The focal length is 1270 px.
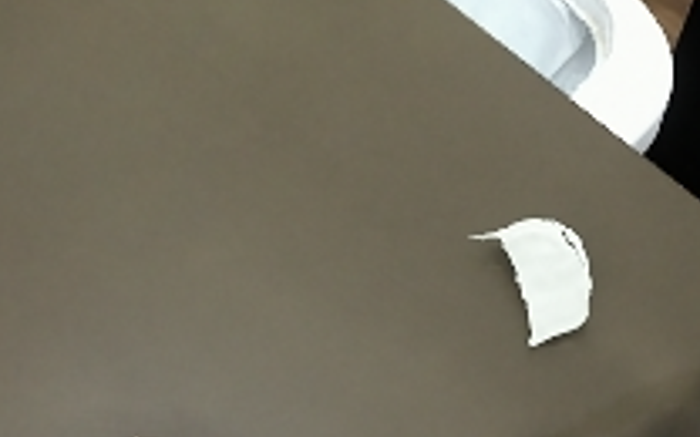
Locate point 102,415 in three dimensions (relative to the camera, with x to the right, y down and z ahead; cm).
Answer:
(-4.2, 3.4, 21.6)

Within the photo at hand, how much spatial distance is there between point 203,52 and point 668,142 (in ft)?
2.630

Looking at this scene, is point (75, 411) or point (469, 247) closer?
point (75, 411)

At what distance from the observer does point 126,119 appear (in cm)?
25.3

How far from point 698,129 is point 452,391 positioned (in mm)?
801

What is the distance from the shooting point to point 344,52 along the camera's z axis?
26.8 cm

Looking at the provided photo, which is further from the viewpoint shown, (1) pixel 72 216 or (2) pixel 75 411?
(1) pixel 72 216

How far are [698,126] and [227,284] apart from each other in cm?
80.2

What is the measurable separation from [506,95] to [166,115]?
0.070 meters

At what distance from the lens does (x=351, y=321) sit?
0.230 m

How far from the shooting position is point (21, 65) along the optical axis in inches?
10.23

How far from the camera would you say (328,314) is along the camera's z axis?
0.230 metres

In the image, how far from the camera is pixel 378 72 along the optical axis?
0.265 m

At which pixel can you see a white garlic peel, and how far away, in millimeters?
(553, 300), 231 millimeters

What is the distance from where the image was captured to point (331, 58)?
26.6 cm

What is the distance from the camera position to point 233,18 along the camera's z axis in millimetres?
271

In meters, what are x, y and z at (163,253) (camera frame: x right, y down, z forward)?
(-0.035, 0.007, 0.236)
